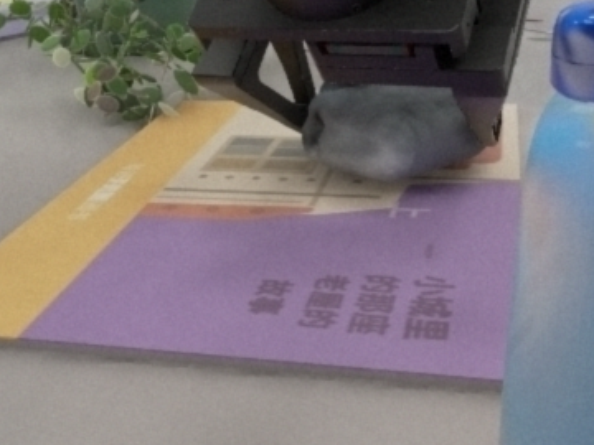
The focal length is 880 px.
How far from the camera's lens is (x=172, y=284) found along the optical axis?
29.6cm

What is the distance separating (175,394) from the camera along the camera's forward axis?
9.59 inches

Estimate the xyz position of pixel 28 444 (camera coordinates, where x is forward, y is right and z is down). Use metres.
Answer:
(0.228, -0.068, 0.057)

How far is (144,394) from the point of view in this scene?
0.245 meters

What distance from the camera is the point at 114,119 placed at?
50.0 centimetres

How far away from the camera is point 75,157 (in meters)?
0.442

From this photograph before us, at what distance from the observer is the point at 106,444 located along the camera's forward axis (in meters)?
0.225

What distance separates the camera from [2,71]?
2.055 ft

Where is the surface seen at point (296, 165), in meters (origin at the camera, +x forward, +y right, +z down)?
(0.397, 0.000, -0.025)

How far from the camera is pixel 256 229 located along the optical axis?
0.333 metres

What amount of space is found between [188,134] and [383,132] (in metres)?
0.140

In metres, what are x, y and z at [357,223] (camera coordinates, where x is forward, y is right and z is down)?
(0.332, 0.023, 0.000)

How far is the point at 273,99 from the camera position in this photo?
368 mm
